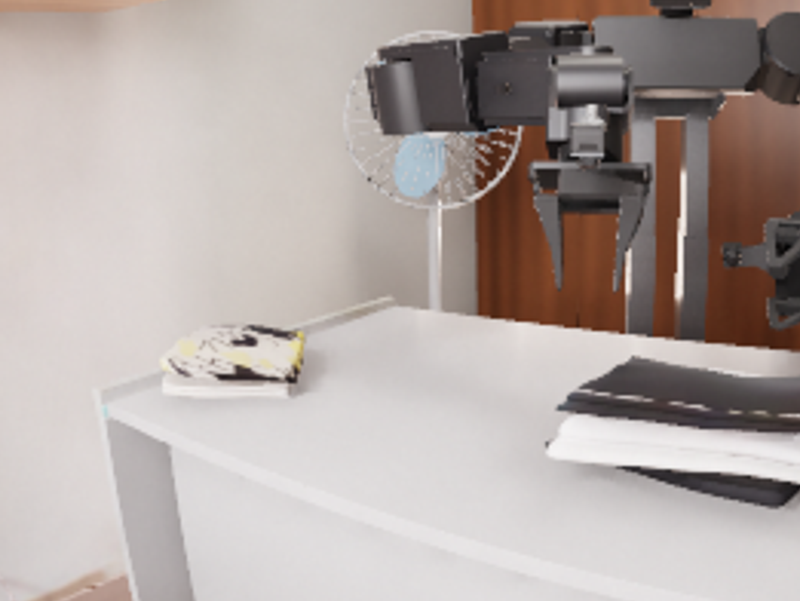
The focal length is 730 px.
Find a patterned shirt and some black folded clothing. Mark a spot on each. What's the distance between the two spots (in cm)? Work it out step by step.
Patterned shirt: at (197, 348), depth ~ 82.7 cm
Black folded clothing: at (718, 400), depth ~ 51.3 cm
Difference across the image ~ 49.2 cm
Depth difference = 82.7 - 51.3 = 31.4 cm
Straight-line distance = sqrt(difference across the image**2 + depth difference**2) = sqrt(49.2**2 + 31.4**2) = 58.4 cm
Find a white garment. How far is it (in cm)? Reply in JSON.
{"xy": [773, 458], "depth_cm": 46.6}
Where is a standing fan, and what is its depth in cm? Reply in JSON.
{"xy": [427, 148], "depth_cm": 168.8}
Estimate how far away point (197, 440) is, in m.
0.673
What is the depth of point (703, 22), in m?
1.039
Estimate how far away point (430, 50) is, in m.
0.774
